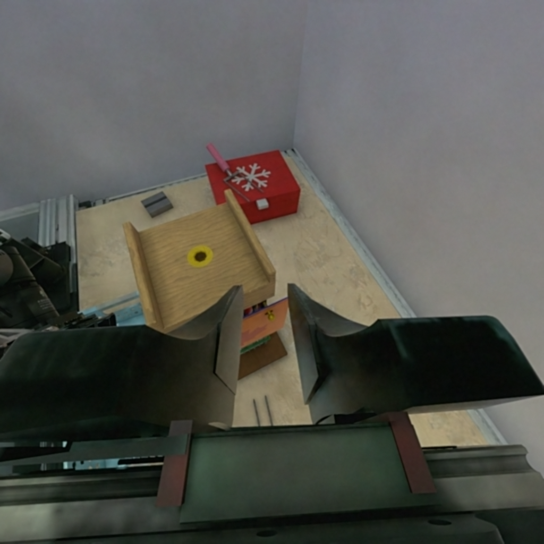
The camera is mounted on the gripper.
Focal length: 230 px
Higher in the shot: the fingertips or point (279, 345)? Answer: The fingertips
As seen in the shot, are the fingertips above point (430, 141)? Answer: Nope
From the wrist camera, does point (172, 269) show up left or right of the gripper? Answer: Left
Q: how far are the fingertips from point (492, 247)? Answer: Around 41.3 cm
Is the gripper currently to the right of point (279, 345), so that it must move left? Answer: Nope
